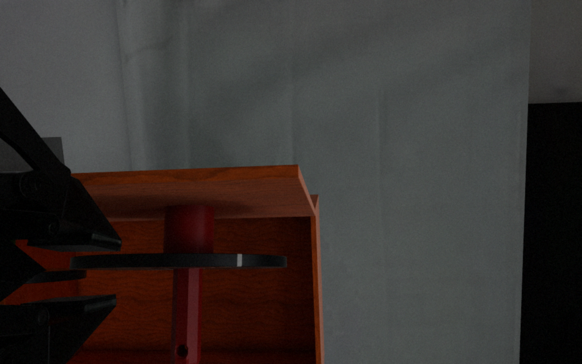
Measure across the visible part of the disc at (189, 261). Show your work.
Actual size ≈ 12.5 cm
Edge pixels: (70, 261), (286, 261)
Size in the image = 286 - 70 = 216 px
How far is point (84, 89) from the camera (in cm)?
83.2
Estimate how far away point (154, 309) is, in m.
0.52
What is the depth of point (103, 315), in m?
0.15
